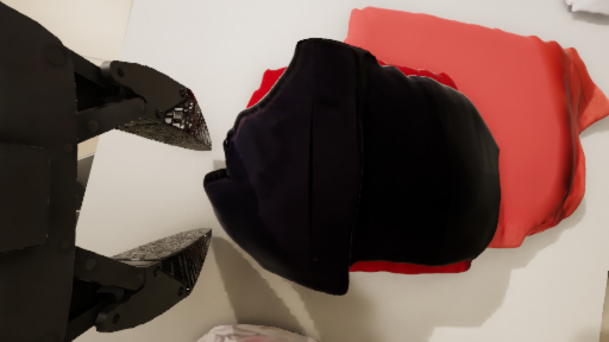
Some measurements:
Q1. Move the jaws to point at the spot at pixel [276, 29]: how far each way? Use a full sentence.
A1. In the wrist camera view, aligning the jaws with the spot at pixel [276, 29] takes a move of 46 mm right and 126 mm up.

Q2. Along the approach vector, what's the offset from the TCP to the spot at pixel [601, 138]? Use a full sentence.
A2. Along the tool axis, the spot at pixel [601, 138] sits beyond the tool tip by 90 mm.

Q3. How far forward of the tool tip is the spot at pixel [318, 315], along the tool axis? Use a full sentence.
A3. Ignoring sideways offset, the spot at pixel [318, 315] is ahead of the fingertips along the gripper's pointing direction by 23 mm.

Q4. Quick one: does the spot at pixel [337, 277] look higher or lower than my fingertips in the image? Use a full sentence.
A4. The spot at pixel [337, 277] is lower in the image.

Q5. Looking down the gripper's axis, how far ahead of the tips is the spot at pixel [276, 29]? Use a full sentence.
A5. Looking down the gripper's axis, the fingertips are behind the spot at pixel [276, 29] by 16 mm.

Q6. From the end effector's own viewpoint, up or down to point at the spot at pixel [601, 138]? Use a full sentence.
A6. As shown by the wrist cam, the gripper reaches the spot at pixel [601, 138] in aim by moving up.

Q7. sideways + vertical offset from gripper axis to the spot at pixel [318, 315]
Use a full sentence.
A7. Relative to where the gripper currently aims, the spot at pixel [318, 315] lies 78 mm right and 96 mm down.

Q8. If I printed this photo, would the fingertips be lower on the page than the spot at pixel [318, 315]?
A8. No.

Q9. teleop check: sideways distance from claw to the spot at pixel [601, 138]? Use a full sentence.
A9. The lateral move that lines the hand up with the spot at pixel [601, 138] is 336 mm right.

